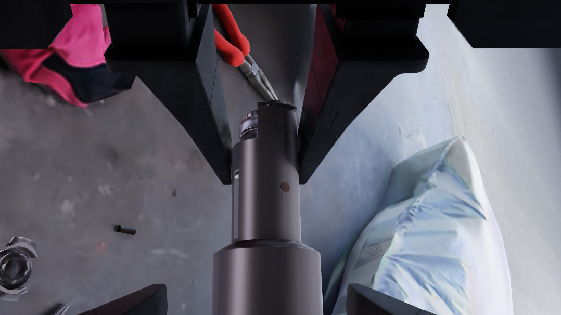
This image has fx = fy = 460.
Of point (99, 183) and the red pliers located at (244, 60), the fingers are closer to point (99, 183).
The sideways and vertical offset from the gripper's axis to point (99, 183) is 5.0 inches left and 1.3 inches down.
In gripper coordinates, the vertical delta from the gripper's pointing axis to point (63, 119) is 0.7 inches up.
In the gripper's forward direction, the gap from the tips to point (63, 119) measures 8.2 inches.
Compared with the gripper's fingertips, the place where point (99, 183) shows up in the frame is higher.
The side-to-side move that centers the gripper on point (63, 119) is 5.9 inches left.
